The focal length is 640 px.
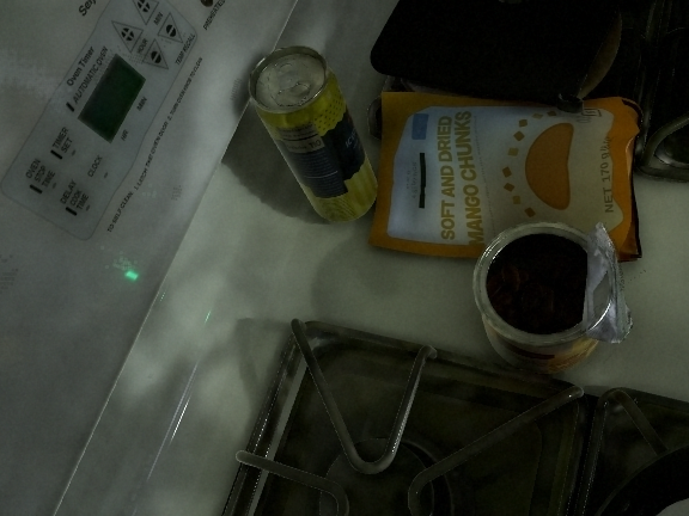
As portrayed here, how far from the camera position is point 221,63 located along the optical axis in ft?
1.35

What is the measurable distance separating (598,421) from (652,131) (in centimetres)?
23.5

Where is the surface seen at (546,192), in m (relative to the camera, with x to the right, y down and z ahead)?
(0.140, -0.045, 0.441)

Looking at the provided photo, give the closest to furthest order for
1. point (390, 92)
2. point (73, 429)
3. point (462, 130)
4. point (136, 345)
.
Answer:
point (73, 429)
point (136, 345)
point (462, 130)
point (390, 92)

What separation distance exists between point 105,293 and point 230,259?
16.3cm

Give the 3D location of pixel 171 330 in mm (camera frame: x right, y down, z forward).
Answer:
(-123, 52, 469)

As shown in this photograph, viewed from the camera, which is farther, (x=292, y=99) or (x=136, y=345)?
(x=136, y=345)

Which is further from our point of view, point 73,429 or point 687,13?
point 687,13

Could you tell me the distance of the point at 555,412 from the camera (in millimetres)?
432

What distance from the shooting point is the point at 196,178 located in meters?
0.40

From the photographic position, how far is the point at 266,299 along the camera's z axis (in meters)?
0.52

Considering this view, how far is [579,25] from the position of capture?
484mm

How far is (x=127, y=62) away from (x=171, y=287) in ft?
0.54

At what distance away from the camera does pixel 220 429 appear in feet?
1.57

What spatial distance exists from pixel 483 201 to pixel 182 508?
307 millimetres

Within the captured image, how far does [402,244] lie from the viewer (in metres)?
0.50

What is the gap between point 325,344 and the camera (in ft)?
1.62
